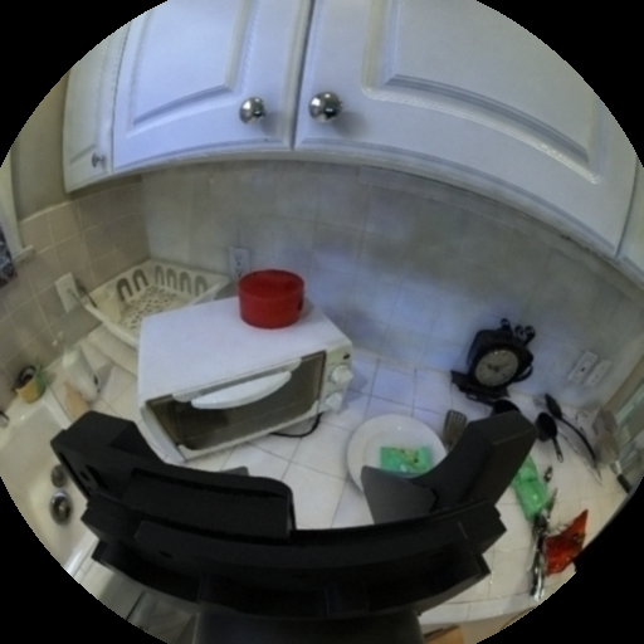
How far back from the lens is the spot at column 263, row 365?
approx. 13.5 in
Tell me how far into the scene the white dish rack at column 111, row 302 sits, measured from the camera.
approx. 22.7 in
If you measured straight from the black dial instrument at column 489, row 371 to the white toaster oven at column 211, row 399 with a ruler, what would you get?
approx. 24.4 in
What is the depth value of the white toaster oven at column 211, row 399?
approx. 11.2 in
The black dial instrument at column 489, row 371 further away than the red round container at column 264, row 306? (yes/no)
yes
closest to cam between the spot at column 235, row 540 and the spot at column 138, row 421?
the spot at column 235, row 540
